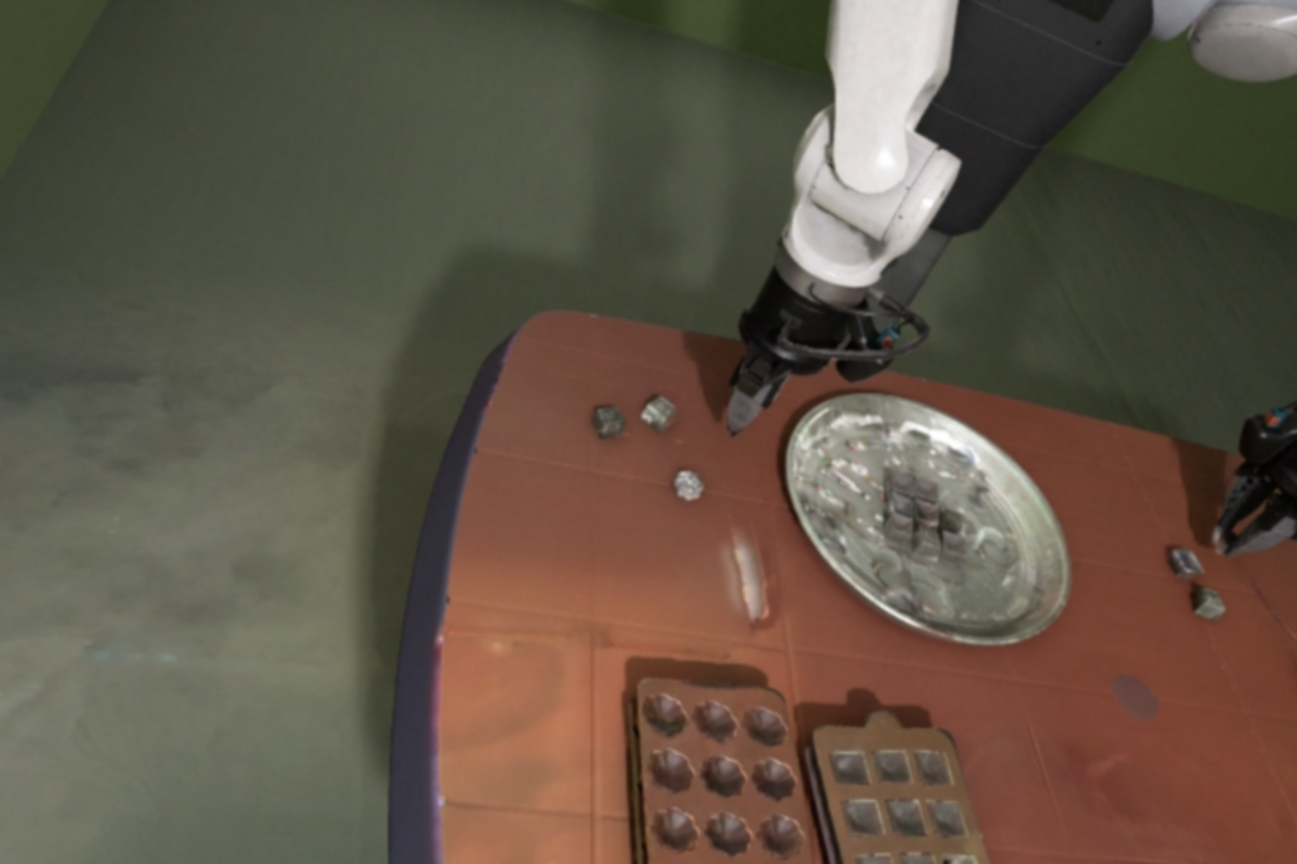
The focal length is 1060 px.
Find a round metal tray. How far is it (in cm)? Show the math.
Pixel: (1006, 514)
Edges: (792, 431), (1061, 610)
Span in the image = √((1061 − 792)² + (610 − 431)²) = 323 px
Real span ≈ 28.8 cm
Distance = focal length × real span / span in the image = 1060 × 28.8 / 323 = 94.5 cm
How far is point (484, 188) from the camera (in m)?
2.429
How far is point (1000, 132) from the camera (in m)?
1.122
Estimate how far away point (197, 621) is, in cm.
150.8
